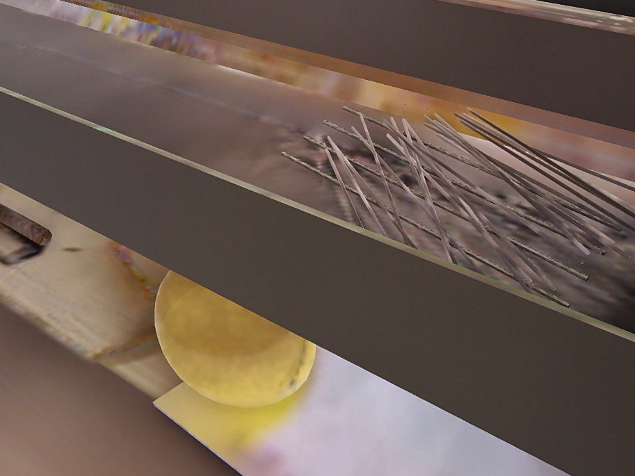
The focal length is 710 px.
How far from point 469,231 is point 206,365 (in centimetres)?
11.1

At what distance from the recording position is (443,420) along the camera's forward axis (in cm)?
28.0

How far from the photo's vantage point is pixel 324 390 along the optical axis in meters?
0.298

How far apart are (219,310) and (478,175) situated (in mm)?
112

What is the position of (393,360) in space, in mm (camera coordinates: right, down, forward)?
(19, 31, 182)

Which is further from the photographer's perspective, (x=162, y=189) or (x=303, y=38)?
(x=303, y=38)

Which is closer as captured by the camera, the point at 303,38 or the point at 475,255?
the point at 475,255

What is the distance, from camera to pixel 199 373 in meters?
0.275

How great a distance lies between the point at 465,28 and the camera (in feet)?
0.940

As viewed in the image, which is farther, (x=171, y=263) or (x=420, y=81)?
(x=420, y=81)

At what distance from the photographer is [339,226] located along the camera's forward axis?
0.564 feet

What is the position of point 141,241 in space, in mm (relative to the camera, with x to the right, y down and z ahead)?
(-58, 1, 235)

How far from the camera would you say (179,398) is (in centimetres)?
30.2

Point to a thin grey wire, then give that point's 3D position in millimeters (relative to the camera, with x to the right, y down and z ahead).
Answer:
(571, 270), at (79, 10, 220)

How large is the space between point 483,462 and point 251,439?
0.295 ft

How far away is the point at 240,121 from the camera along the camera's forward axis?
0.320 m

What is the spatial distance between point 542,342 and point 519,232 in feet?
0.324

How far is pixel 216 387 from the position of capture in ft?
0.904
